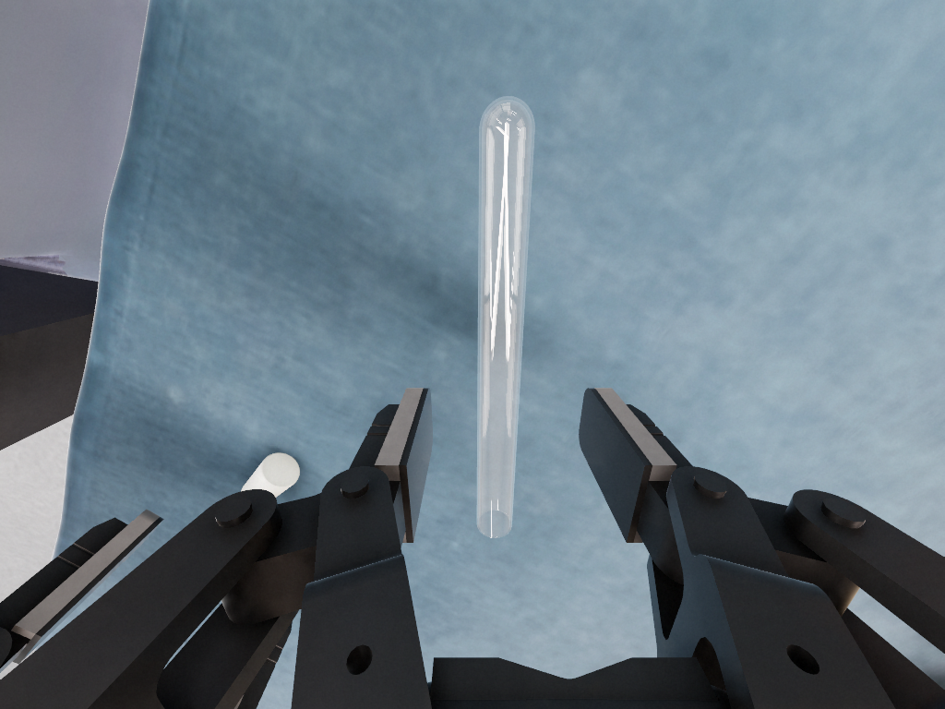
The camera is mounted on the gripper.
Prompt: Aligning with the white stopper. Lateral correction? Vertical correction?
a. left 10.8 centimetres, down 6.6 centimetres b. right 10.8 centimetres, up 6.6 centimetres c. left 10.8 centimetres, up 6.6 centimetres d. right 10.8 centimetres, down 6.6 centimetres
Response: a

Prompt: If I'm the end effector, what's the offset to the point at (832,325) from my fingertips?
a. left 15.5 centimetres, up 1.1 centimetres, forward 6.2 centimetres b. right 15.5 centimetres, up 1.1 centimetres, forward 6.2 centimetres
Response: b

Prompt: what's the forward distance to the white stopper from the fingertips along the approach axis
a. 1.5 centimetres b. 9.9 centimetres c. 2.8 centimetres d. 5.2 centimetres
Response: d

Prompt: depth of the glass test tube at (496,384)
a. 101.4 centimetres b. 53.3 centimetres c. 28.0 centimetres d. 14.7 centimetres
Response: d

Prompt: I'm aiming for the point at (89,430): left or right from here?
a. left b. right
Response: a

Prompt: what sideways move puts the gripper in line with the point at (925,140)?
a. right 16.1 centimetres b. left 16.1 centimetres
Response: a

Prompt: does the gripper's pointing line pass within 2 centimetres of the glass test tube
a. Yes b. No
Response: a

